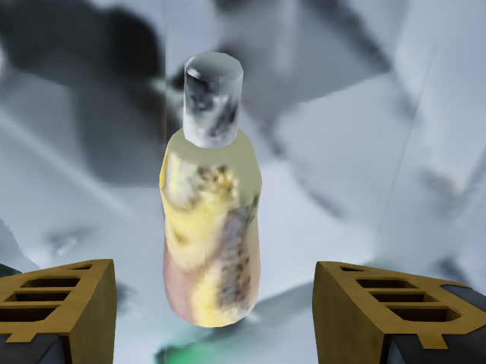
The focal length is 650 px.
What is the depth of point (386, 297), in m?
0.124
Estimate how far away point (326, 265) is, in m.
0.149
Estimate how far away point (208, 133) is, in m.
0.160
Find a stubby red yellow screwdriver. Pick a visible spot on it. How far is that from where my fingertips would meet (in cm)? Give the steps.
Where the fingertips would meet: pixel (214, 286), depth ≈ 16.2 cm
Stubby red yellow screwdriver: pixel (215, 194), depth ≈ 16.5 cm
Ahead = object depth - fingertip depth = 16.5 - 16.2 = 0.3 cm
Right of the fingertips ≈ 0.0 cm
Down from the fingertips ≈ -2.3 cm
Total distance = sqrt(ahead^2 + right^2 + down^2) = sqrt(0.3^2 + 0.0^2 + (-2.3)^2) = 2.3 cm
